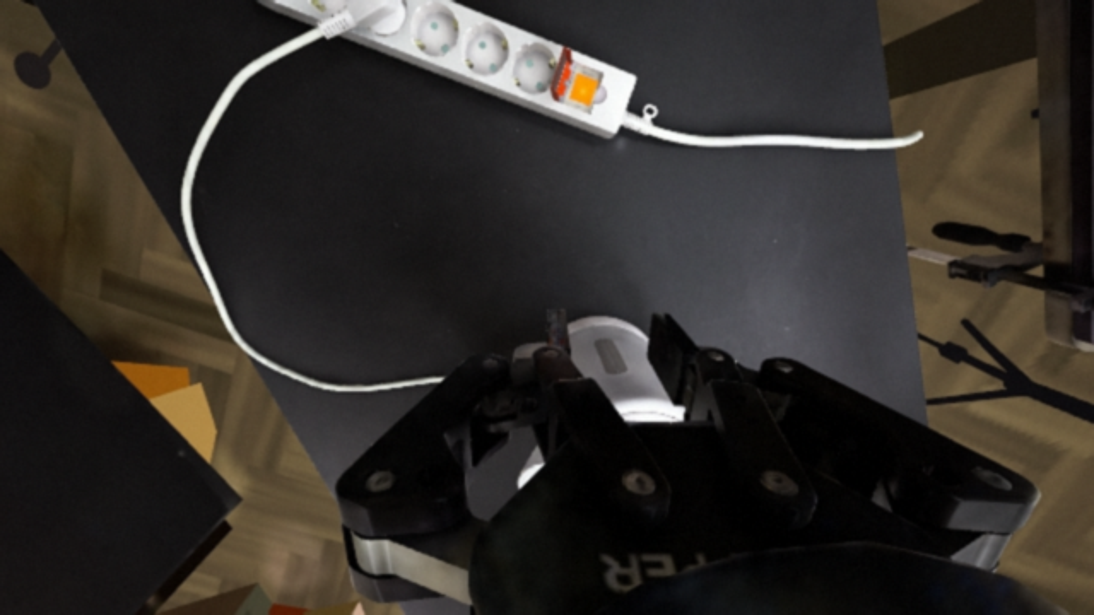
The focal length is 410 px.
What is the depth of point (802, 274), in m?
0.427
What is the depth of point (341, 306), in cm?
42.8
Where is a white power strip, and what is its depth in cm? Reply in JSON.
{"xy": [465, 46], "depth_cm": 34.4}
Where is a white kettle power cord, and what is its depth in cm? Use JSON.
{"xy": [288, 46], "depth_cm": 30.8}
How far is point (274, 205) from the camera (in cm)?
40.0
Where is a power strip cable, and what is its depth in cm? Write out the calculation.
Position in the image: (660, 132)
Edges: (653, 135), (915, 141)
Span in the image = √((915 - 653)² + (141 - 135)²) = 262 px
Physical span ≈ 25.5 cm
Distance = focal length × physical span / span in the image = 410 × 25.5 / 262 = 39.9 cm
